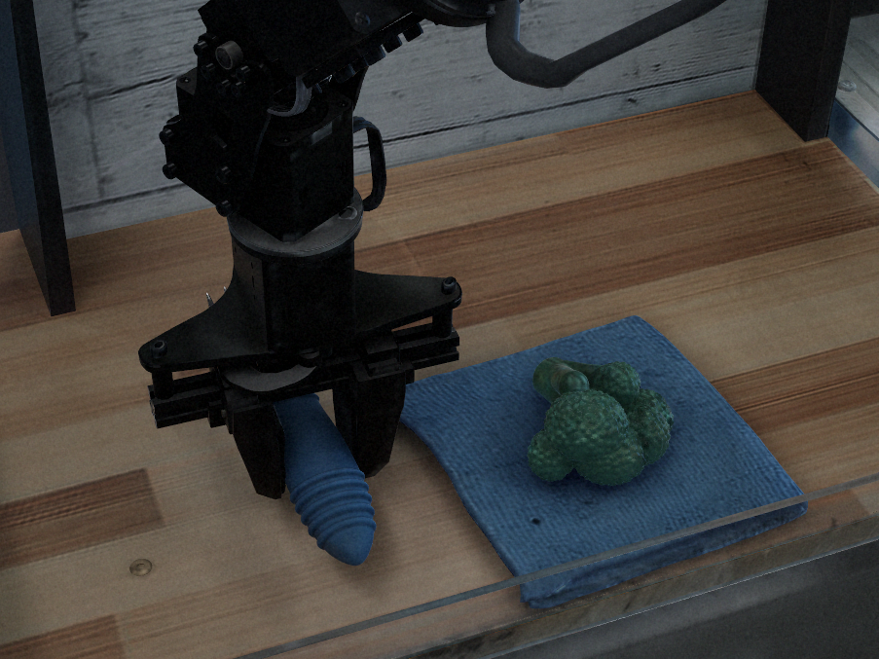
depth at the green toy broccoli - 53.8cm
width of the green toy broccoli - 4.4cm
